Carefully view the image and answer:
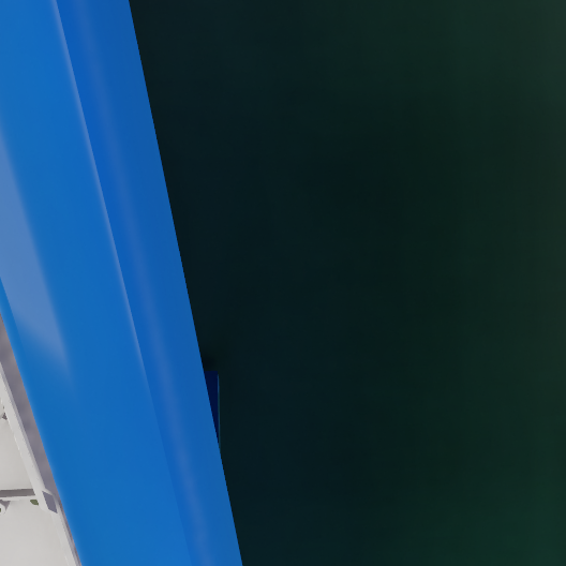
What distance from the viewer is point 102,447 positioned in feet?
0.35

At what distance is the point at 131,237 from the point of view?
9.7 cm

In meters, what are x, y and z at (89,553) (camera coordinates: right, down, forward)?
(-0.020, 0.029, 0.116)

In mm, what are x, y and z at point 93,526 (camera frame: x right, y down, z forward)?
(-19, 25, 114)

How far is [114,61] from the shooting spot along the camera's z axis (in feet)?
0.30

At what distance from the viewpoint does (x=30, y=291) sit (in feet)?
0.32

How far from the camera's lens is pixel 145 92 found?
100 millimetres

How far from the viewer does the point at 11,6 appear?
0.08m

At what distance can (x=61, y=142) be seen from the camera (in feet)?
0.29

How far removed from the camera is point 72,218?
3.65 inches

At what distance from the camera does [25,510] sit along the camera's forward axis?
210 mm
